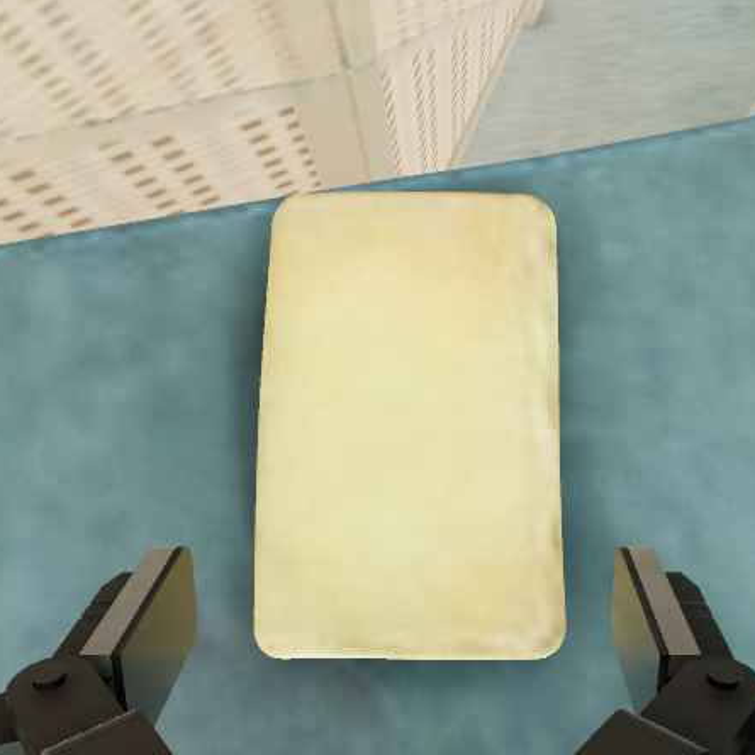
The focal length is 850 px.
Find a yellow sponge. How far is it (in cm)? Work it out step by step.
Pixel: (423, 355)
Opposite edges: (410, 191), (410, 658)
Span in pixels = 658 - 191 = 467 px
Actual span: about 10.8 cm
Depth = focal length * actual span / span in pixels = 850 * 10.8 / 467 = 19.7 cm
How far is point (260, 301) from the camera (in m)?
0.236
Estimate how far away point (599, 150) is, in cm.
24.8
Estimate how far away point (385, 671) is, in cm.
21.3
